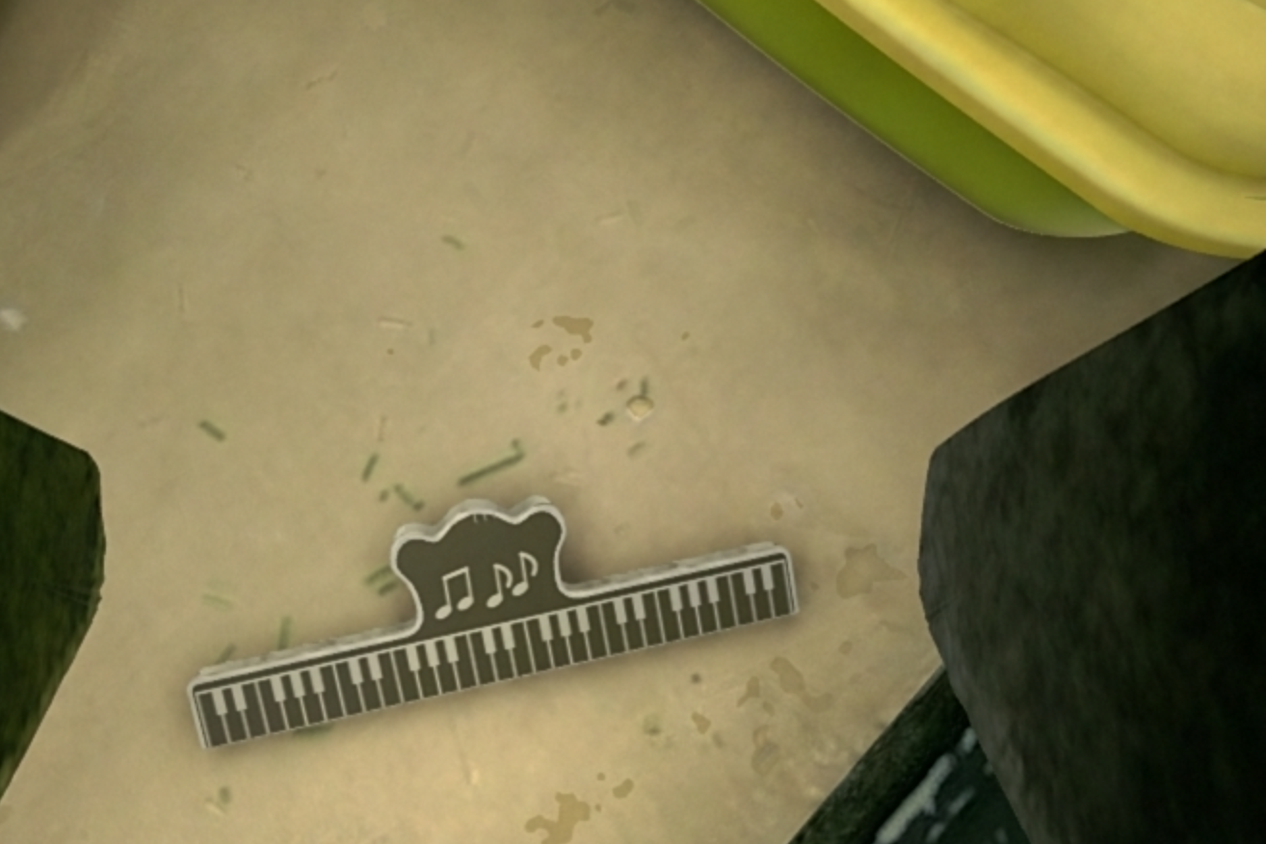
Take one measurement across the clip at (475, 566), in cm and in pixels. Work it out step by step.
Real span ~ 4.5 cm
Edges: (460, 501), (502, 681)
Span in pixels = sqrt((502 - 460)**2 + (681 - 501)**2) = 185 px
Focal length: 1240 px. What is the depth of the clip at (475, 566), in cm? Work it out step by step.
Distance = focal length * real span / span in pixels = 1240 * 4.5 / 185 = 30.2 cm
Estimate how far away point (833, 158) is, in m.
0.347
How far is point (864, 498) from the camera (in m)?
0.321
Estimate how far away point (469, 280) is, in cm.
33.4
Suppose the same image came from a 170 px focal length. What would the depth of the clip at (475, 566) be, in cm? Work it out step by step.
Distance = focal length * real span / span in pixels = 170 * 4.5 / 185 = 4.1 cm
